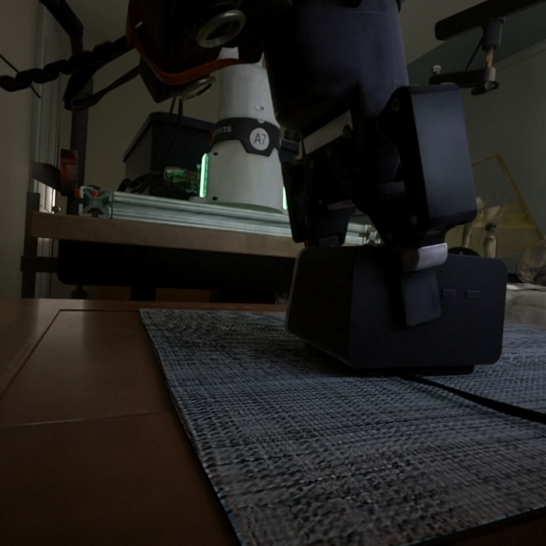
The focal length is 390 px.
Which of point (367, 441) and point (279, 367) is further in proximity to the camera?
point (279, 367)

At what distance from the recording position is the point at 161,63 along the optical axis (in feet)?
0.64

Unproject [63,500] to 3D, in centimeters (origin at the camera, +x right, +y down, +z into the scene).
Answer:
(-4.6, 5.0, 8.5)

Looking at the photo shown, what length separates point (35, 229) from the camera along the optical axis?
47.5cm

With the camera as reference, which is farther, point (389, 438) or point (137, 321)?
point (137, 321)

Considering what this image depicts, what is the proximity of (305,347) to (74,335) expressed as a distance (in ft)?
0.50

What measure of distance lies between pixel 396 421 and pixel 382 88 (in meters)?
0.15

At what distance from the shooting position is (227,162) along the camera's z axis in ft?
2.05

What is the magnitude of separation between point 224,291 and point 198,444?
494 mm

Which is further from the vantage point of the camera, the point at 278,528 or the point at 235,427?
the point at 235,427

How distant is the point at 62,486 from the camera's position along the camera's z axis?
0.296 ft

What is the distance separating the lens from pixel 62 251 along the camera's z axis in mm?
495

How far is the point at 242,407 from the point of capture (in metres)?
0.14

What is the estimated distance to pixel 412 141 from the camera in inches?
6.03

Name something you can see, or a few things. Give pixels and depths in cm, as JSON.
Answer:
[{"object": "clock power cable", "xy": [488, 403], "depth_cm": 15.4}, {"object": "black alarm clock", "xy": [345, 305], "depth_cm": 18.5}]

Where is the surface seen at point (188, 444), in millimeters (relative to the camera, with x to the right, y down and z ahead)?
(-25, 51, 115)

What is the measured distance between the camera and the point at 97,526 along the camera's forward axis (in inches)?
3.07

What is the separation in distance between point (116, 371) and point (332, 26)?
0.627 ft
